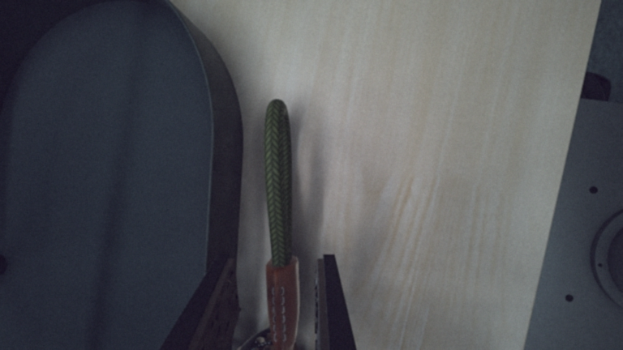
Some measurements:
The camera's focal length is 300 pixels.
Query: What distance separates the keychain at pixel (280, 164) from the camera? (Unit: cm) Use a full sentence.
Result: Relative to the camera, the keychain at pixel (280, 164) sits at a depth of 10.7 cm.
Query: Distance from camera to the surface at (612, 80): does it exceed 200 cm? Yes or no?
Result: No.
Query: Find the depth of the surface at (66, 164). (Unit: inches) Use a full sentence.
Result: The camera sees the surface at (66, 164) at a depth of 6.4 in.
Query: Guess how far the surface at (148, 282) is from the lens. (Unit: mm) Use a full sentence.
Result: Measured from the camera, the surface at (148, 282) is 151 mm away.
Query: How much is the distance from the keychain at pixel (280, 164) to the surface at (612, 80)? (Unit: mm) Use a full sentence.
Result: The vector from the keychain at pixel (280, 164) to the surface at (612, 80) has a length of 1046 mm.
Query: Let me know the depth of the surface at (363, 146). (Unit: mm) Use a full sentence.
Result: The distance between the lens and the surface at (363, 146) is 133 mm.
